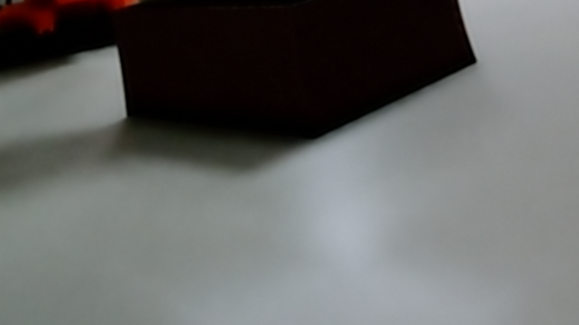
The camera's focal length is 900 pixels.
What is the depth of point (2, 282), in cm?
26.4
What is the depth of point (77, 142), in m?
0.405
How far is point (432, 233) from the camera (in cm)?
24.8
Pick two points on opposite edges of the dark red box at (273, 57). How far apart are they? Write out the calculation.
Actual span ≈ 16.2 cm
Edges: (124, 94), (461, 11)
Apparent span = √((461 - 124)² + (94 - 11)²) = 347 px
